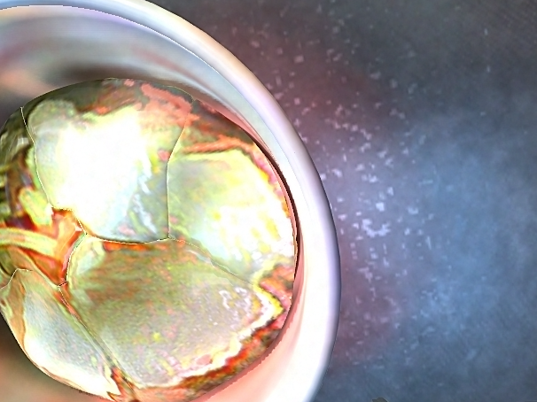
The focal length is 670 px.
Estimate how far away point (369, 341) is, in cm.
29.0
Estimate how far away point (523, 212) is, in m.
0.27
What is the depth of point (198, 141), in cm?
22.3
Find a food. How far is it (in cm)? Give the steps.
Pixel: (87, 169)
Endpoints: (84, 230), (113, 78)
Size in the image = √((113 - 84)² + (230 - 78)²) = 155 px
True size ≈ 5.4 cm
Depth = focal length · true size / size in the image = 670 · 5.4 / 155 = 23.3 cm
